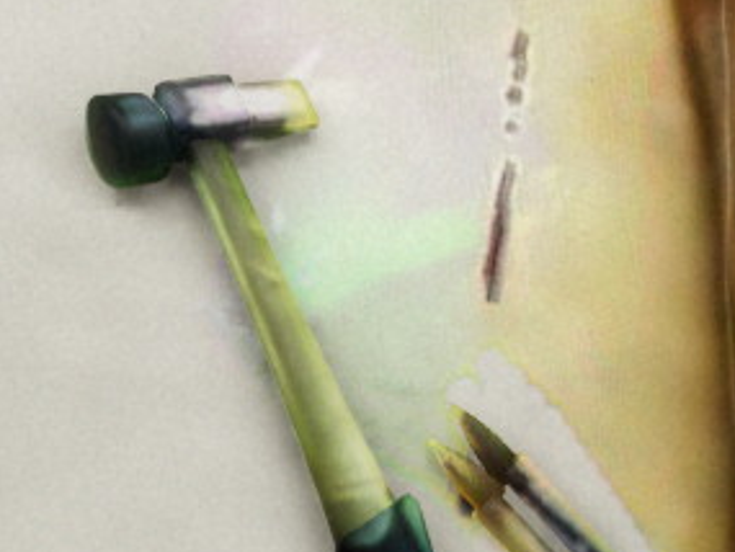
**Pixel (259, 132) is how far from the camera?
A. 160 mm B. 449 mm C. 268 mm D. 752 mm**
C

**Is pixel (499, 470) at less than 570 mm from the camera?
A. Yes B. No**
A

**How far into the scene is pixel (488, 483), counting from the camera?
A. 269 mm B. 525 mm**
A

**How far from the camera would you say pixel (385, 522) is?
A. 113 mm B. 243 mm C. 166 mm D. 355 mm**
B

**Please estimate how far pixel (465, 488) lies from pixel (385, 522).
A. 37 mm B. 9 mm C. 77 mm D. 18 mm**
A

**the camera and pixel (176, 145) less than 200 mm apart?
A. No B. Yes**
A

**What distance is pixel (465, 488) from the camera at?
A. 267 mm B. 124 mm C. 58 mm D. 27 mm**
A

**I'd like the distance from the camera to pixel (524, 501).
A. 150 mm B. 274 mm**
B

